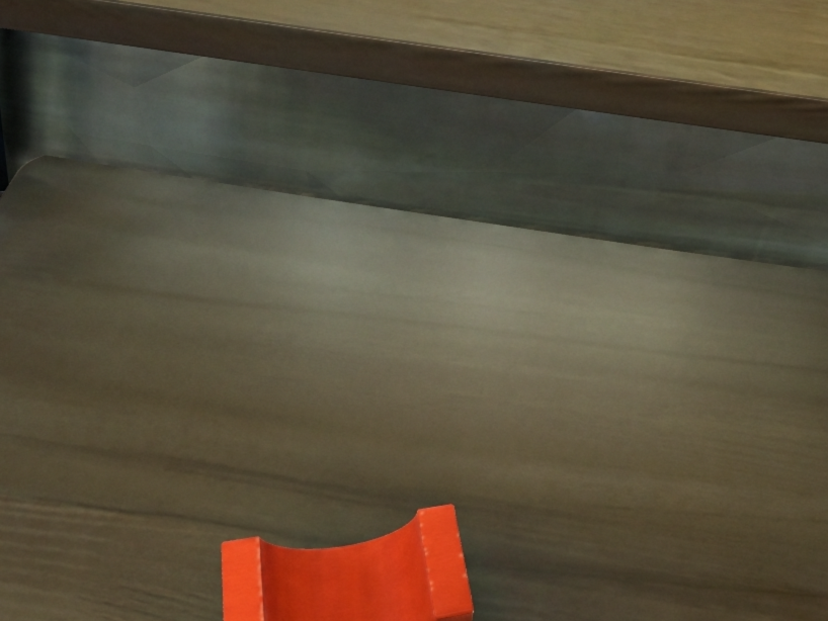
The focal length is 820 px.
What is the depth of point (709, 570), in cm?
30.1
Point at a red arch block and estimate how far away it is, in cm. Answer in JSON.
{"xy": [264, 601], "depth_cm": 20.0}
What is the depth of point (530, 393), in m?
0.337
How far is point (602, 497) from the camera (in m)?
0.314
